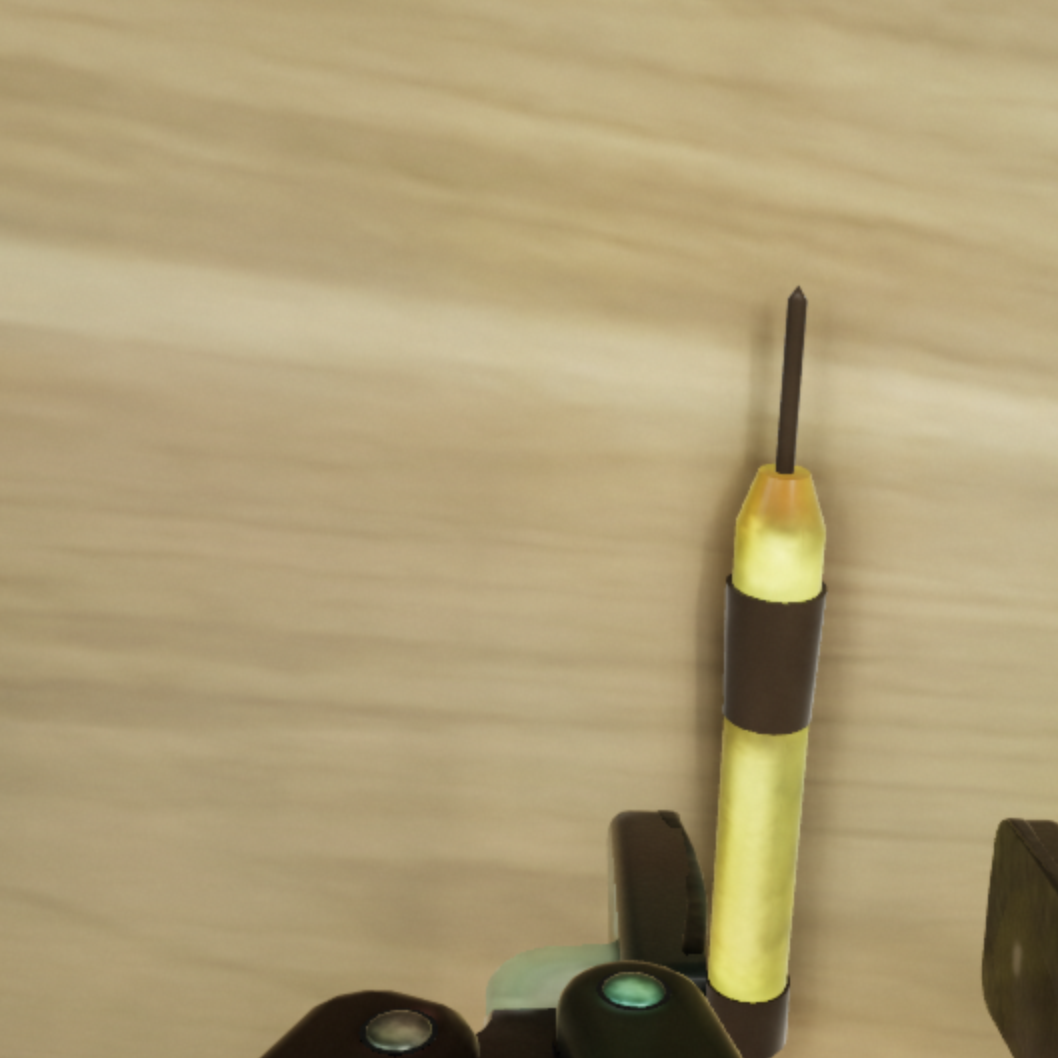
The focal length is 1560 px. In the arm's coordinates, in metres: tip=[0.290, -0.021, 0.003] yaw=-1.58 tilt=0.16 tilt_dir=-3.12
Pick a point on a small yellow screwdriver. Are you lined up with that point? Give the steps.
Small yellow screwdriver: at (767, 563)
Spot straight below the gripper: (771, 702)
Gap right in the image ≈ -0.002 m
Gap up in the image ≈ 0.020 m
Image right, in the arm's axes = (cos(yaw), sin(yaw)) = (cos(-1.58), sin(-1.58)) = (-0.009, -1.000)
Image up, in the arm's axes = (-sin(yaw), cos(yaw)) = (1.000, -0.009)
Move = gap right × image right + gap up × image up = -0.002 × (-0.009, -1.000) + 0.020 × (1.000, -0.009) = (0.020, 0.002) m
Goal = tip + move = (0.290, -0.021) + (0.020, 0.002) = (0.310, -0.019) m
Distance to move = √(0.020² + 0.002²) = 0.02010 m
Lined up (within 0.02 m)? 0.02010 ≥ 0.02, so no
